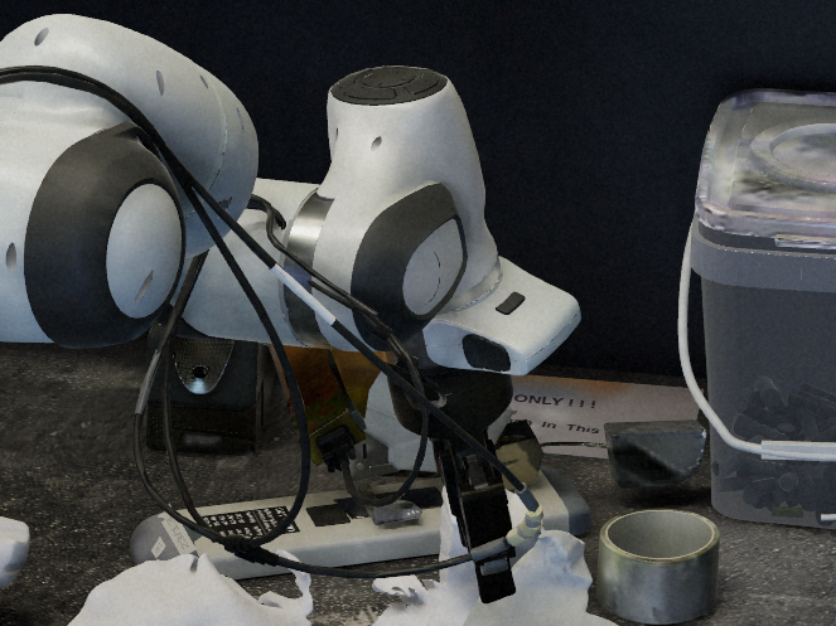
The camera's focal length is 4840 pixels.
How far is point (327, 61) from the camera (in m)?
3.605
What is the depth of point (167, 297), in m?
2.446
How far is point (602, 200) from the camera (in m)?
3.618
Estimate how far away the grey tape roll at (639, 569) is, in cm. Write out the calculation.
Actual size ≈ 8.3 cm
Opposite edges: (597, 563), (718, 569)
Apparent size = √((718 - 597)² + (569 - 563)²) = 121 px
Distance = focal length × actual size / apparent size = 4840 × 8.3 / 121 = 332.0 cm
